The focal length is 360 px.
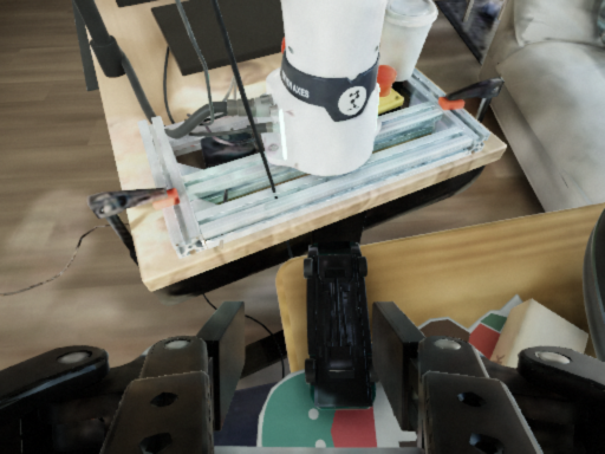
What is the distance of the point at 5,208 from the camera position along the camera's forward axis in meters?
1.42

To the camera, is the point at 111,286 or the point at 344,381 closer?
the point at 344,381

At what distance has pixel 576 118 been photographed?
1.26 m

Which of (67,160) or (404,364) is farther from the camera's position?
(67,160)

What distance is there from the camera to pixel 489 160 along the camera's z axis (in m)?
0.62

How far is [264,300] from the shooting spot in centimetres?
117.8

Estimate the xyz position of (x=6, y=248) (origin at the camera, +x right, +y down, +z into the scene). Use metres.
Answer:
(-1.075, 0.079, 1.307)

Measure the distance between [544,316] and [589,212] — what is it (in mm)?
90

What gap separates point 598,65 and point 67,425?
6.094ft

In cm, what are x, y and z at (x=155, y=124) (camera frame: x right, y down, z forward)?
(-24.0, -16.7, 58.7)

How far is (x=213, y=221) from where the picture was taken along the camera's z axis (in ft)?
1.54

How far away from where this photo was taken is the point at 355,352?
136 millimetres

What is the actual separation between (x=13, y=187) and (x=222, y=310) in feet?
5.96

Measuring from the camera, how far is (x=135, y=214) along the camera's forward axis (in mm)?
524

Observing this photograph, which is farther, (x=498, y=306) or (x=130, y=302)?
(x=130, y=302)

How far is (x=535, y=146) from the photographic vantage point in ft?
4.48

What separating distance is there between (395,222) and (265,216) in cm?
96.0
